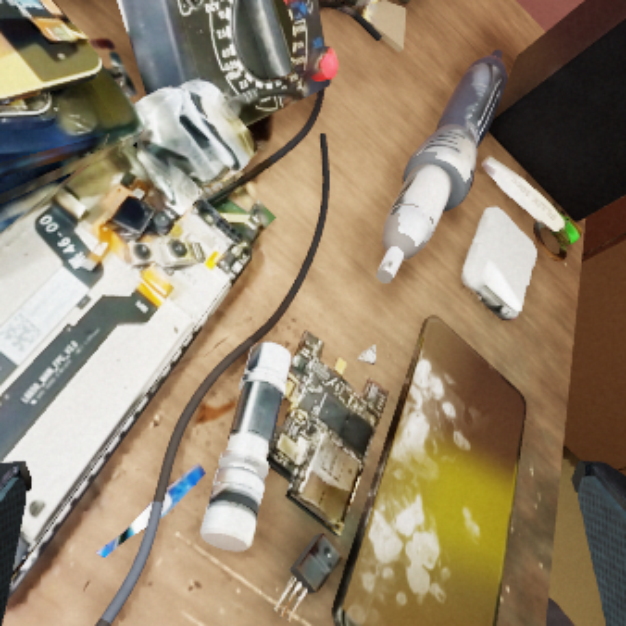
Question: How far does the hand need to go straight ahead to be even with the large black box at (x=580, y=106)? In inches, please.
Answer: Around 13.2 in forward.

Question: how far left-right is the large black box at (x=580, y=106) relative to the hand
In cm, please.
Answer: That's 18.4 cm to the right.

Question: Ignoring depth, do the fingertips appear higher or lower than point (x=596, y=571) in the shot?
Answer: In the shot, the fingertips appear higher than point (x=596, y=571).

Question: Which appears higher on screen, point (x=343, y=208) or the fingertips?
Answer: In the photo, point (x=343, y=208) appears higher than the fingertips.

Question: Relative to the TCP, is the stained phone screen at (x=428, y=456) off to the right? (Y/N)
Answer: Y

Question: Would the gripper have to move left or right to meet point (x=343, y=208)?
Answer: Confirmed: right.

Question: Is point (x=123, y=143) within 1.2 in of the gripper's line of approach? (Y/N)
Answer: N

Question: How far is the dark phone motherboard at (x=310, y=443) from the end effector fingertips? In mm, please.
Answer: The gap is 158 mm.

